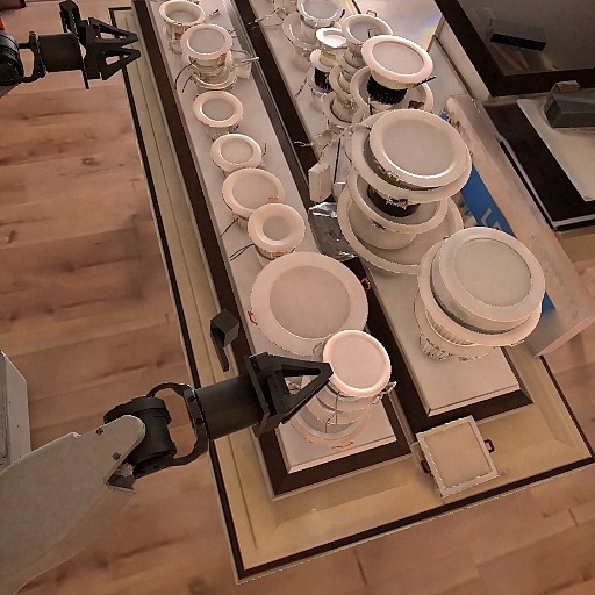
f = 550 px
What's the as-the-crow-flies distance from the spot at (284, 467) to the big flat white downlight at (302, 282)?
10.9 inches

Quick check: how far is the spot at (273, 487) from the spot at (47, 464)?
15.2 inches

At what distance from the camera does the spot at (288, 336) appear?
30.6 inches

Give the depth of the big flat white downlight at (302, 282) relative to the camera.
32.5 inches

Is the spot at (97, 507) or the spot at (284, 467) the nearer one?
The spot at (97, 507)

depth of the spot at (227, 289)
37.5 inches

Give me the direct distance from the spot at (288, 336) to the spot at (97, 507).
13.6 inches

Looking at this photo, is the spot at (205, 230) or the spot at (47, 464) farther from where the picture was taken?
The spot at (205, 230)

